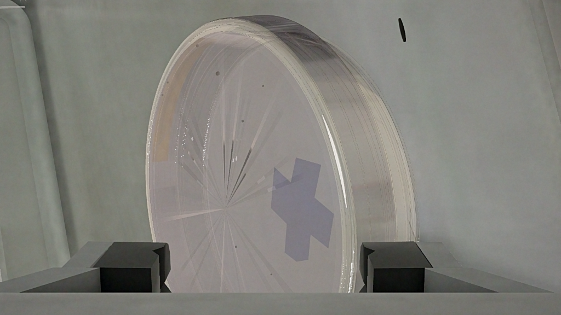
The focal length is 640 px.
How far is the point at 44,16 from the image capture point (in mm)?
325

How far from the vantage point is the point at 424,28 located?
131mm

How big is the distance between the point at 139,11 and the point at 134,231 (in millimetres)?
88

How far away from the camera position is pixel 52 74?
32.3 centimetres

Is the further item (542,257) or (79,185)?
(79,185)

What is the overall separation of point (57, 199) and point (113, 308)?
27.7 cm

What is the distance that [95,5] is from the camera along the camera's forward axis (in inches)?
10.65

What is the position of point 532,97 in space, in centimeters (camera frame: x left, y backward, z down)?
(-4.4, -11.3, -1.1)

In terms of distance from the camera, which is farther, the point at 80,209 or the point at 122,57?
the point at 80,209

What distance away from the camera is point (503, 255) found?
121 millimetres

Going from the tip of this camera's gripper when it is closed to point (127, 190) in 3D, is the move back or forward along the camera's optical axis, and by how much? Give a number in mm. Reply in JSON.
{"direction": "forward", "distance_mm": 140}

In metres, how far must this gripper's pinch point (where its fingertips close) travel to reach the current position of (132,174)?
0.15

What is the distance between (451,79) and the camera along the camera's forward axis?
12.7 cm

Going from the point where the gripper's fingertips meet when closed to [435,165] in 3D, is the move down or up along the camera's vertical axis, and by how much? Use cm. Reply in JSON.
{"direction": "up", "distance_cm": 2.1}

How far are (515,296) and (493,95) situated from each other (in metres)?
0.06

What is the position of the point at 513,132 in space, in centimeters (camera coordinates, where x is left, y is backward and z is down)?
(-4.2, -11.7, -0.5)

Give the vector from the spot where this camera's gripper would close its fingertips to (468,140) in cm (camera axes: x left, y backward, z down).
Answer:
(-3.9, -0.2, -2.6)

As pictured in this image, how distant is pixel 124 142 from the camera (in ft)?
0.85

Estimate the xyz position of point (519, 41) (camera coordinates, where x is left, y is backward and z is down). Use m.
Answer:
(-0.043, -0.114, -0.021)

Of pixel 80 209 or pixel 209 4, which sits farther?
pixel 80 209

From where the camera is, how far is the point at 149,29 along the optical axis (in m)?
0.23

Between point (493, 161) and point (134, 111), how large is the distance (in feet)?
0.53

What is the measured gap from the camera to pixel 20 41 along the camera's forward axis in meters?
0.33

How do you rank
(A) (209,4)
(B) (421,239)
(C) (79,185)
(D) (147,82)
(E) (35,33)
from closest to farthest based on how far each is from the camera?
(B) (421,239) < (A) (209,4) < (D) (147,82) < (C) (79,185) < (E) (35,33)

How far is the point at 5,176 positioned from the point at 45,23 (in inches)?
3.11

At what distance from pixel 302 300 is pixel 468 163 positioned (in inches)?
2.77

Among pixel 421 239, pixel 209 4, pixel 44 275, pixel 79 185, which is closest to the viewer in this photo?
pixel 44 275
